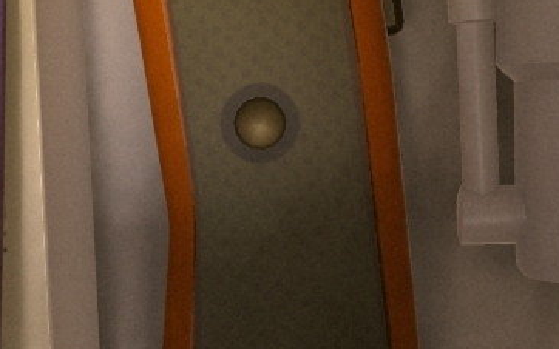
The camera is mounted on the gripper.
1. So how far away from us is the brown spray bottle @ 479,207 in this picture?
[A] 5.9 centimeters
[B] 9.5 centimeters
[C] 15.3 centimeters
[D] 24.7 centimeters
C
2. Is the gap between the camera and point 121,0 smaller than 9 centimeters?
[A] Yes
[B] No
B
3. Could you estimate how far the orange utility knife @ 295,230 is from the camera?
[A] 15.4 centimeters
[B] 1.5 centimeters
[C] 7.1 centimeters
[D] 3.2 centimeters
A
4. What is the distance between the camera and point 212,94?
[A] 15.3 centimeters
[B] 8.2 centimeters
A
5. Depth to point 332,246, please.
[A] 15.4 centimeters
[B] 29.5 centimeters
A
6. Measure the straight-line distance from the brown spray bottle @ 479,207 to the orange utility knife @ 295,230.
2.2 centimeters
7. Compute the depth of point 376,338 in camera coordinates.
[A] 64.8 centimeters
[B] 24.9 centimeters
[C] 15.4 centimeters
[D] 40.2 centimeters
C
